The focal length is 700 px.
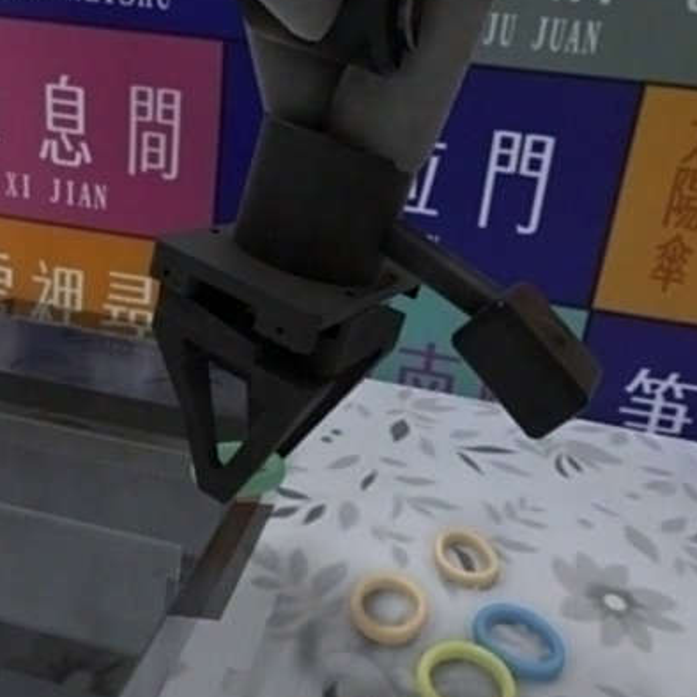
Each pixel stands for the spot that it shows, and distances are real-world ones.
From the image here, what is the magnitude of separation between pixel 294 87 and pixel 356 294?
2.75 inches

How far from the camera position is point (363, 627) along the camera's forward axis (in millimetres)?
326

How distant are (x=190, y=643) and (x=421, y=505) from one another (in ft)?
0.563

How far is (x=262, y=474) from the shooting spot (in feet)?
0.920

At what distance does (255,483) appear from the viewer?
278 millimetres

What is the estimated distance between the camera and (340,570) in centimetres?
36.7

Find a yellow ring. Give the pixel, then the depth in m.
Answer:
[494, 662], 0.315 m

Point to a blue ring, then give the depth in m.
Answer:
(558, 664), 0.318 m

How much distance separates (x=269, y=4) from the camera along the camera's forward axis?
172 millimetres

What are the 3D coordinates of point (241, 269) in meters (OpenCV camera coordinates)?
(-0.034, -0.025, 0.221)

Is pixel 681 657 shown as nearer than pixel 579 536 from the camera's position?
Yes

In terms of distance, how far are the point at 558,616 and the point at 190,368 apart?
0.750 feet

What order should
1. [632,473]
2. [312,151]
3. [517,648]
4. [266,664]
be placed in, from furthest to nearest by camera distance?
[632,473]
[517,648]
[266,664]
[312,151]

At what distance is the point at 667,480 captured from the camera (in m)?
0.505

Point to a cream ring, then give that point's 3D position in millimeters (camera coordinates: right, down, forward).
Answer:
[464, 538], at (64, 105, 400)

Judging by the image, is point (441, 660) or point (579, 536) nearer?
point (441, 660)

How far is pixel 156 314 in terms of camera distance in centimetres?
24.3

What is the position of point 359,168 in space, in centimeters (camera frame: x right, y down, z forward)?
(0.3, -5.7, 21.9)

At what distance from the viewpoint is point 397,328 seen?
28.6cm

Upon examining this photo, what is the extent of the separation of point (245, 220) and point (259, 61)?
5.2 cm
